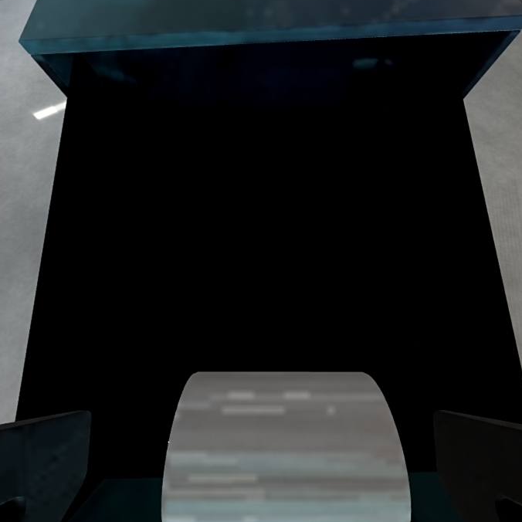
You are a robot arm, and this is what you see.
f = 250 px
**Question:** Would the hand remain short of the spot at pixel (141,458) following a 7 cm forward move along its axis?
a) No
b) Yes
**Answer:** a

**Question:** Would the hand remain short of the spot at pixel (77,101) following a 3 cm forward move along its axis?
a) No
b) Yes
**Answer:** a

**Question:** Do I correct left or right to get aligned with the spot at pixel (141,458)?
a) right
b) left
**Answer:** b

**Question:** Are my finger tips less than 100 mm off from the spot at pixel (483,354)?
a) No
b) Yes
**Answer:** b

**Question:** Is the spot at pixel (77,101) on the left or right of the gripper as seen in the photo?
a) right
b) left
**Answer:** b

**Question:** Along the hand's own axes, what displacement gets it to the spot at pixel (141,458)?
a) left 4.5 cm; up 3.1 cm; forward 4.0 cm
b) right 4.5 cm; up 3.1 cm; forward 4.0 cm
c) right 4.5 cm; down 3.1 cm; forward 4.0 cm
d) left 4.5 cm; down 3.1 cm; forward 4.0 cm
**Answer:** d

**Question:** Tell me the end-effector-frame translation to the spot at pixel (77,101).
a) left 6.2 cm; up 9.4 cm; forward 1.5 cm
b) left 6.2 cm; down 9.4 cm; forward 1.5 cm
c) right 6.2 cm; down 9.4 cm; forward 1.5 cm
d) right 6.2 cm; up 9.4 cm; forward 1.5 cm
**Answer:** a

